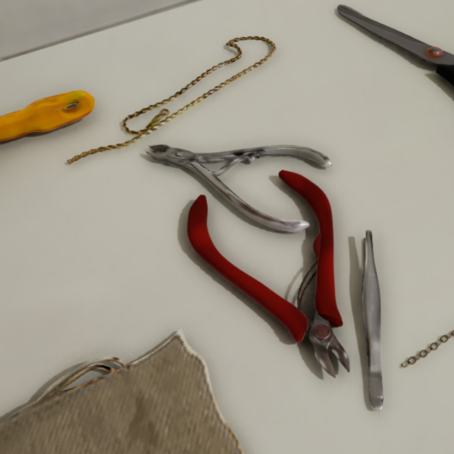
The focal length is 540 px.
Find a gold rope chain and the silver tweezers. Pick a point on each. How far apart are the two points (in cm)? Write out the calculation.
Gold rope chain: at (157, 117), depth ~ 34.4 cm
Silver tweezers: at (373, 309), depth ~ 25.0 cm
Difference across the image ~ 15.5 cm
Depth difference = 34.4 - 25.0 = 9.4 cm
Total distance = sqrt(difference across the image**2 + depth difference**2) = sqrt(15.5**2 + 9.4**2) = 18.1 cm
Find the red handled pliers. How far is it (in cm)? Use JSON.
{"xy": [320, 326], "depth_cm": 24.2}
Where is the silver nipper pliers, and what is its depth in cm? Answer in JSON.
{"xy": [249, 154], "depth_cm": 31.7}
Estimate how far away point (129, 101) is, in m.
0.360
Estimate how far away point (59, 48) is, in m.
0.402
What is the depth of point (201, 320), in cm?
25.4
